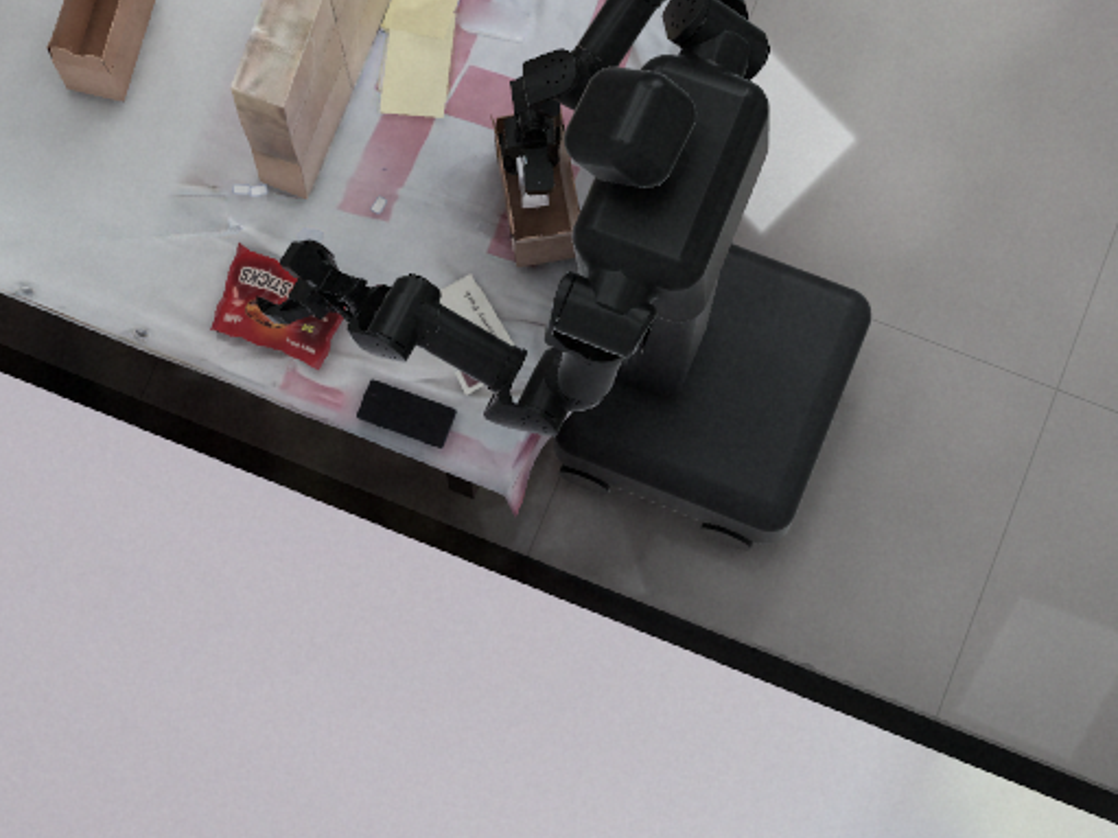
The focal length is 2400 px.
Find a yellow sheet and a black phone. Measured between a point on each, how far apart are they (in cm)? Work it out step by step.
Yellow sheet: at (412, 86), depth ≈ 418.7 cm
Black phone: at (397, 414), depth ≈ 403.6 cm
Difference across the image ≈ 57.1 cm
Depth difference = 418.7 − 403.6 = 15.1 cm
Distance = √(difference across the image² + depth difference²) = √(57.1² + 15.1²) = 59.1 cm
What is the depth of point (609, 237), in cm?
337.4
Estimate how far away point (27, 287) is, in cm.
412.9
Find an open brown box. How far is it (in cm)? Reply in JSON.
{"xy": [92, 38], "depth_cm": 424.0}
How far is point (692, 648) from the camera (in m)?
4.423
